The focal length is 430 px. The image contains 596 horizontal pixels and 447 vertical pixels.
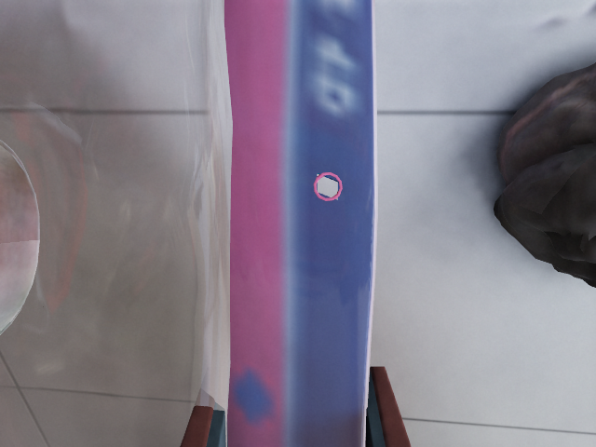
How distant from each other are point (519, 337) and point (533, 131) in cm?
25.4

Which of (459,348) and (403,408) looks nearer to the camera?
(459,348)

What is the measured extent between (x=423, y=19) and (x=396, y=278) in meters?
0.250

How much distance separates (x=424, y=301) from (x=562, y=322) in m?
0.147

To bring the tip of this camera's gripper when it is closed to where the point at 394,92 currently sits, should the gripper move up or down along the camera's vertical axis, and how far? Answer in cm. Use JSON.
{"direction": "up", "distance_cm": 16.1}

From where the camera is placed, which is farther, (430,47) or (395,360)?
(395,360)

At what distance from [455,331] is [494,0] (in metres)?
0.332

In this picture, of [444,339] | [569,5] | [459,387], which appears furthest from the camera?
[459,387]

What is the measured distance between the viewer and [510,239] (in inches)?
16.40

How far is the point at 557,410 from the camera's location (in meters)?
0.525

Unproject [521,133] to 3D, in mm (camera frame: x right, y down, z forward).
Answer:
(175, -70, 336)

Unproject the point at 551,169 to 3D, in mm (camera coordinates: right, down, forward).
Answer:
(183, -39, 309)

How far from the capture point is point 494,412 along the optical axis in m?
0.539

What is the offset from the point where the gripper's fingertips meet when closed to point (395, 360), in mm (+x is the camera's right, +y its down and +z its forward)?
(117, 114, 386)

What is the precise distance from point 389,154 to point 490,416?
1.252 feet

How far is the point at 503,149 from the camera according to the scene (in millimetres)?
353

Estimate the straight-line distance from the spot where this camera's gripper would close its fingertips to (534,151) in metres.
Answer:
0.291

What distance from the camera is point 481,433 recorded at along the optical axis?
0.562 meters

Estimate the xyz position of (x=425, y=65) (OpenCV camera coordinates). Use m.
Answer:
(0.103, -0.128, 0.347)

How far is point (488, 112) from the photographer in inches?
14.16

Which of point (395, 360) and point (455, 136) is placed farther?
point (395, 360)

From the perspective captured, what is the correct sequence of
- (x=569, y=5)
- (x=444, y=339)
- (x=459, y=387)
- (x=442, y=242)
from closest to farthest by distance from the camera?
(x=569, y=5) → (x=442, y=242) → (x=444, y=339) → (x=459, y=387)

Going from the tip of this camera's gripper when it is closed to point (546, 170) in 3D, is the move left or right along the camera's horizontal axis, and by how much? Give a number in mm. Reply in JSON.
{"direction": "right", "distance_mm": 181}

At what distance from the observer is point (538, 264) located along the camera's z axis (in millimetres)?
426

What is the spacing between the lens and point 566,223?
0.310m

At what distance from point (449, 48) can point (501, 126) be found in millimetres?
81

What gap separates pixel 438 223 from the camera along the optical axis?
417mm
